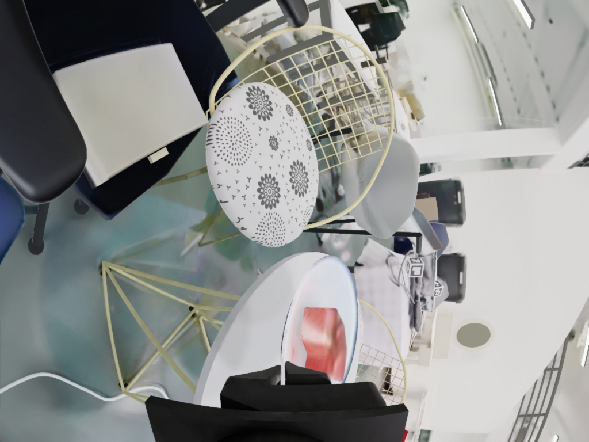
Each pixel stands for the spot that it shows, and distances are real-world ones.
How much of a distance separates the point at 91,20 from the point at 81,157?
37.5 cm

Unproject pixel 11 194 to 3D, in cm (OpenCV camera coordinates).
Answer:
(-40.1, -3.8, 22.9)

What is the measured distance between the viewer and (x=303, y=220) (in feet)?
2.46

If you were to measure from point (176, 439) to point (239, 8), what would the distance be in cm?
74.0

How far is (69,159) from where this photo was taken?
0.547 ft

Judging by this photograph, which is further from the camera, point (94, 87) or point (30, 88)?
point (94, 87)

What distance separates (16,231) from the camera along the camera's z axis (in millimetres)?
243

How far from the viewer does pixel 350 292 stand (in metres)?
0.30

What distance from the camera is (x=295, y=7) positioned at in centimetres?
46.4

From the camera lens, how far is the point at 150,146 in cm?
37.0

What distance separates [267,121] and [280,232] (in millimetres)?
274

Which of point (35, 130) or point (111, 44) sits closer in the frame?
point (35, 130)

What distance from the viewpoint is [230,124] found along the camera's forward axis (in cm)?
52.7

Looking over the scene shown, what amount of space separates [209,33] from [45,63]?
0.52m

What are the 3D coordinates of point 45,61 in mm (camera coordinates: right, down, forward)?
(-217, -139, 131)

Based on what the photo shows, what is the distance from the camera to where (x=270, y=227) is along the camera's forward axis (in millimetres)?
622
